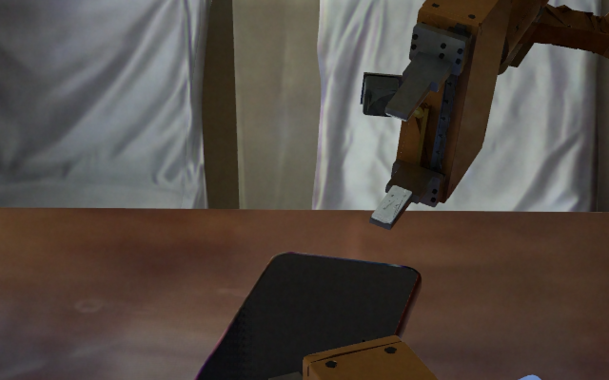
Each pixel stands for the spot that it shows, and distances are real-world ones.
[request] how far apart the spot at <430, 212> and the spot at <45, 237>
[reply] 36.3 cm
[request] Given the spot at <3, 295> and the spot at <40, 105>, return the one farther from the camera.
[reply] The spot at <40, 105>
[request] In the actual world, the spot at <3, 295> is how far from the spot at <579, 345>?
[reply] 47.9 cm
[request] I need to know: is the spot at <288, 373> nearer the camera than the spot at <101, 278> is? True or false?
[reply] True
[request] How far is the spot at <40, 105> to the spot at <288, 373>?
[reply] 138.8 cm
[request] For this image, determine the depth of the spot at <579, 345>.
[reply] 98.0 cm
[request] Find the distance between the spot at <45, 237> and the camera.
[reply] 114.9 cm
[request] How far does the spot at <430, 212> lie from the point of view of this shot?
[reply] 119.0 cm
